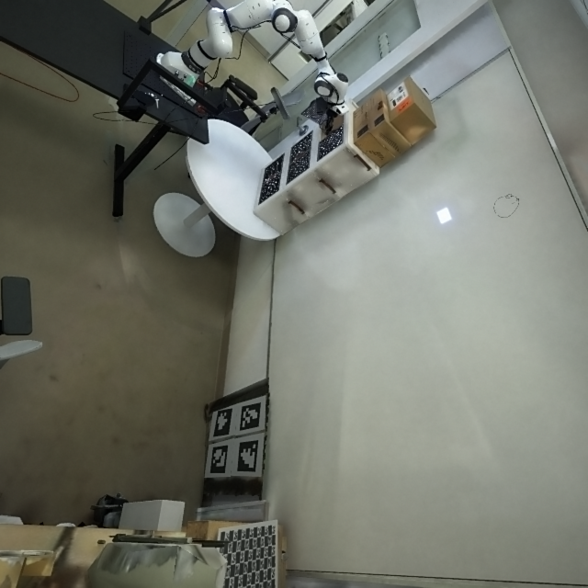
Would you say the brown cardboard box at (412, 120) lies more than 4 m from where the camera is? Reply YES or NO.
Answer:
NO.
What's the range from the camera to the cabinet tier at (299, 156), in m? Number only.
Answer:
2.68
Compute the depth of the office chair at (12, 293) in camera coordinates. Measure in m. Number only.
Answer:
1.61
If I'm looking through this camera, how far away is the spot at pixel (130, 332), in m? Number only.
Answer:
2.68
At what distance from the camera does the spot at pixel (579, 15) appear, in m? Number only.
Answer:
2.01
Give me the depth of the spot at pixel (453, 67). Measure in m. Number only.
Answer:
2.50
Where along the depth axis is the spot at pixel (324, 240), counting from the camera, in m? Number only.
Answer:
2.74
